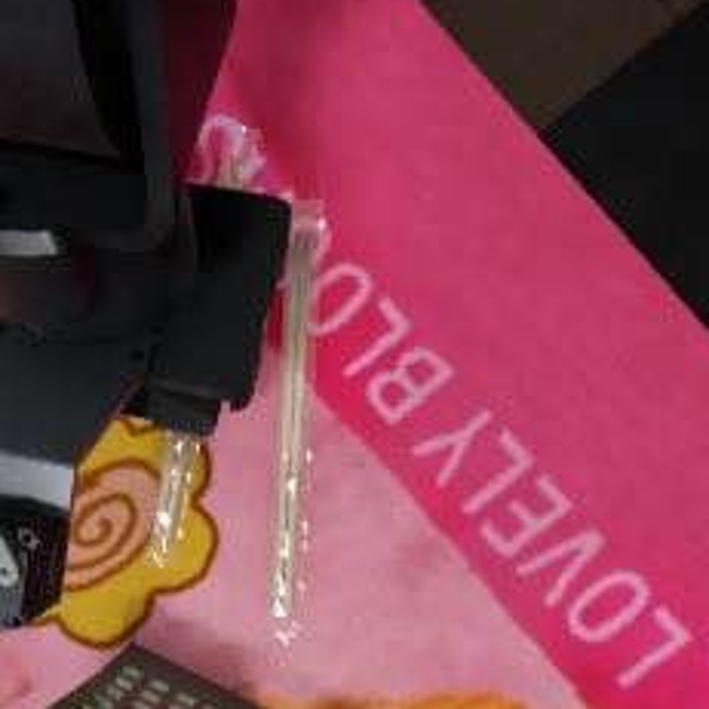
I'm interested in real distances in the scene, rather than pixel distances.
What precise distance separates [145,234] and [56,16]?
39mm

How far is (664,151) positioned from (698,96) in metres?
0.065

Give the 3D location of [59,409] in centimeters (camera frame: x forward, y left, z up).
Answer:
(14.7, 7.9, -1.6)

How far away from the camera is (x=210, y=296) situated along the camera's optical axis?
17.5 cm

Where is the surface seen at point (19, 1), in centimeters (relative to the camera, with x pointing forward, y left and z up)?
(8.7, 4.5, 4.4)

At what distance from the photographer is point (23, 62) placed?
9.2 cm

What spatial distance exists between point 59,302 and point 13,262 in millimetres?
14

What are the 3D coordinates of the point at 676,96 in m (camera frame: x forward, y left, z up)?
(0.821, -0.320, 0.241)

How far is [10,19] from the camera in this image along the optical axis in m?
0.088

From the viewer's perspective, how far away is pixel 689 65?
830mm

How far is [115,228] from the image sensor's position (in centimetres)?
12.1

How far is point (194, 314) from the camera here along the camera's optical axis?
172mm

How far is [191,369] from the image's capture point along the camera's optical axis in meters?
0.163

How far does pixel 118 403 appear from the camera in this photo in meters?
0.151

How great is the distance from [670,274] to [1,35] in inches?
30.79

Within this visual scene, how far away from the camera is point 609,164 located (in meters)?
0.798
